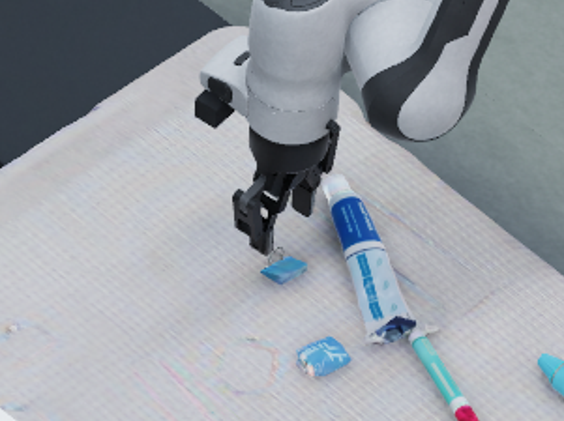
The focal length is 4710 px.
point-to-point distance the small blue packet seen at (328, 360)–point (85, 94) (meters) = 1.2
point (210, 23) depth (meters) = 5.7
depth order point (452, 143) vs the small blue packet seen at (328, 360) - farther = point (452, 143)
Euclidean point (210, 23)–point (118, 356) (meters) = 1.3
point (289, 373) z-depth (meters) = 4.5
